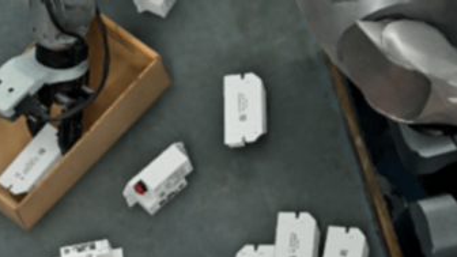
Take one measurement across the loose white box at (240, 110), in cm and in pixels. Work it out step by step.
Physical size ≈ 4.3 cm
Edges: (224, 110), (265, 110)
Size in pixels = 265 - 224 = 41 px
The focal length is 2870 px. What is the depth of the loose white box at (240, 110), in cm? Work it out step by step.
Depth = focal length * physical size / size in pixels = 2870 * 4.3 / 41 = 301.0 cm
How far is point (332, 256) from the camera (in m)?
2.918
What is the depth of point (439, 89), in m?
2.676
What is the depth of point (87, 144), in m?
3.029
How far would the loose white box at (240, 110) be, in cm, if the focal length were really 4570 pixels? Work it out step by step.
Depth = focal length * physical size / size in pixels = 4570 * 4.3 / 41 = 479.3 cm
